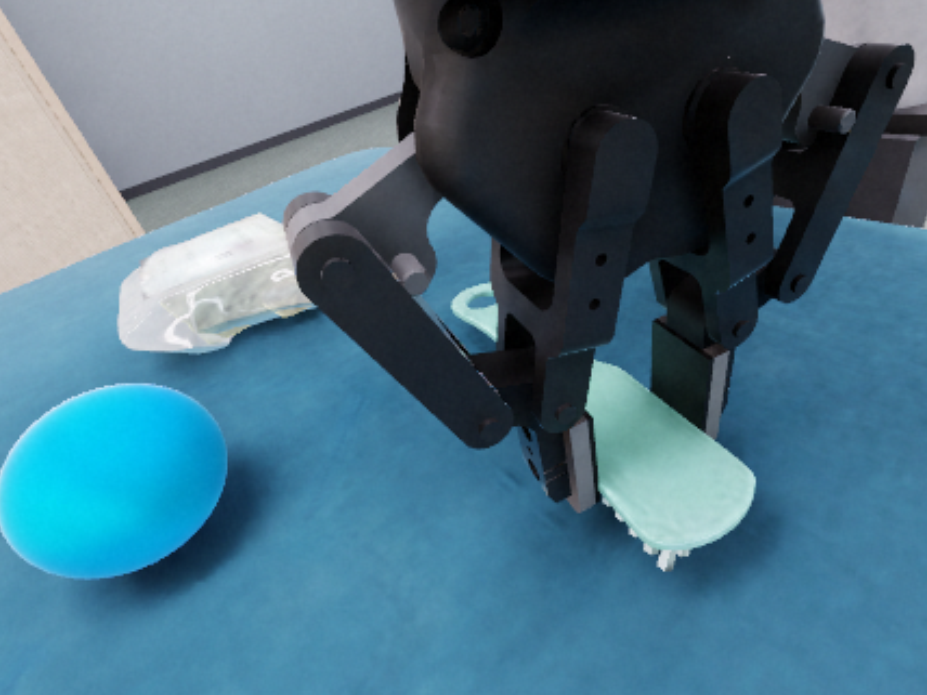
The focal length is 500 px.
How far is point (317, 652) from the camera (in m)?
0.143
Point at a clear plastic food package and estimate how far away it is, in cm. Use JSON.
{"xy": [176, 308], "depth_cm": 26.8}
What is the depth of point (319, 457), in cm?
20.5
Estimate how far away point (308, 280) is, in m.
0.074
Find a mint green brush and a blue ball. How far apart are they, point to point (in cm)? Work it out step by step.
Mint green brush: at (650, 460), depth ≈ 13.6 cm
Blue ball: at (146, 470), depth ≈ 15.2 cm
Offset in the image plane ≈ 15.0 cm
Depth offset = 15.2 - 13.6 = 1.6 cm
Distance = √(offset in the image plane² + depth offset²) = √(15.0² + 1.6²) = 15.1 cm
